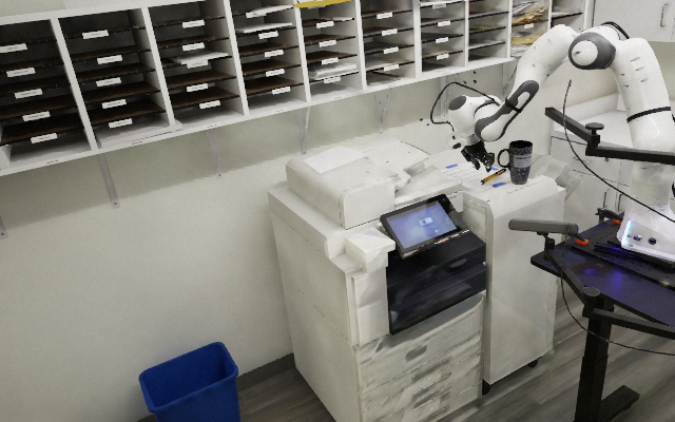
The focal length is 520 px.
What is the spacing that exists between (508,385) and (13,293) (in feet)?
6.943

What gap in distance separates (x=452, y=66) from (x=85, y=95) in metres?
1.457

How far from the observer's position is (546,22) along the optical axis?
7.765 feet

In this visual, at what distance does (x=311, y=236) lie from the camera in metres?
1.866

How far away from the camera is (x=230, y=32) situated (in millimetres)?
1687

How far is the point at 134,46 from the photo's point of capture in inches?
68.61

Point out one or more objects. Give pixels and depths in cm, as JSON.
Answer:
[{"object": "paper sheet", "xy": [345, 157], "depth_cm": 205.5}, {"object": "office machine", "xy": [354, 205], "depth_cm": 175.8}, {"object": "black patterned mug", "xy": [523, 152], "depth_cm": 195.3}]

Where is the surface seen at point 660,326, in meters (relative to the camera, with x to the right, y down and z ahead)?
(0.696, 0.249, 1.115)

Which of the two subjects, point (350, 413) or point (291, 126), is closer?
point (350, 413)

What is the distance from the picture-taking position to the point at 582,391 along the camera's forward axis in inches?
78.82

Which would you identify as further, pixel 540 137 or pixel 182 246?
pixel 540 137

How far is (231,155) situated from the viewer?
214.9 centimetres

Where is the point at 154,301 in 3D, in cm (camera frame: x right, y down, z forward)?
(-77.3, 38.1, 218.5)

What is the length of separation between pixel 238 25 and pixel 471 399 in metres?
1.833

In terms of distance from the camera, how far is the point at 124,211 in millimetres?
2008

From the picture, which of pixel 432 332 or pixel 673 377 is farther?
pixel 673 377

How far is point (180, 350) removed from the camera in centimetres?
232.2

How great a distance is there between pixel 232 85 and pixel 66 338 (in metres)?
1.200
